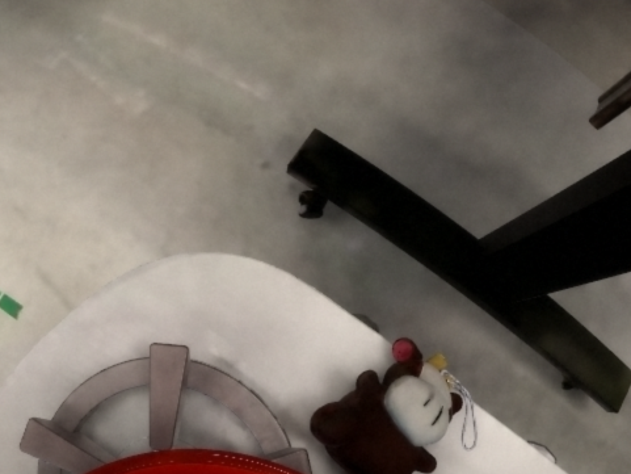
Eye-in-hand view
Looking at this photo, what's the depth of the surface at <619, 265>? Round it. Tell me briefly.
Estimated at 0.40 metres.
Distance between the surface at <619, 265> and the surface at <21, 457> please
Round it. Tell me briefly.
0.47 metres
What is the distance between the camera and the surface at <21, 457>? Round it. Tell me briefly.
Somewhere near 0.21 metres.
Which is further off, the surface at <303, 319> or the surface at <474, 248>? Tell me briefly.
Looks like the surface at <474, 248>.
